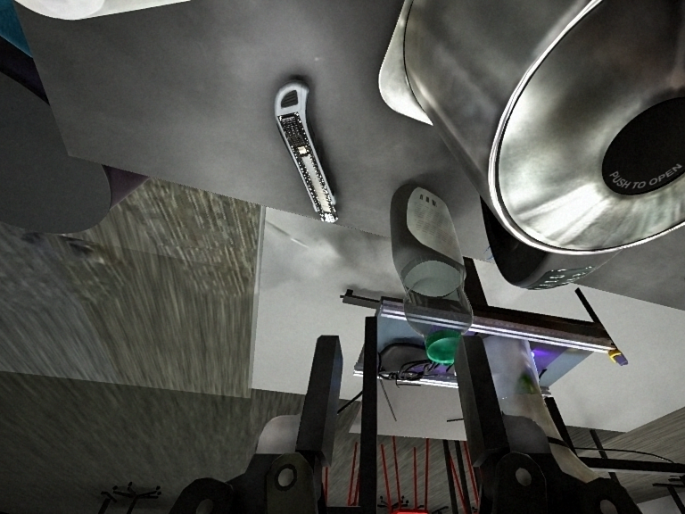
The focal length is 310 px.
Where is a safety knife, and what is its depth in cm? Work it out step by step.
Position in the image: (302, 149)
Endpoints: (287, 81), (320, 216)
Size in pixels = √((320 - 287)² + (216 - 81)²) = 139 px
Actual size ≈ 15.3 cm
Distance from the camera = focal length × actual size / size in pixels = 310 × 15.3 / 139 = 34.1 cm
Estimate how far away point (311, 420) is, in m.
0.09
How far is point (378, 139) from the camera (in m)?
0.35
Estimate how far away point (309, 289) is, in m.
1.80
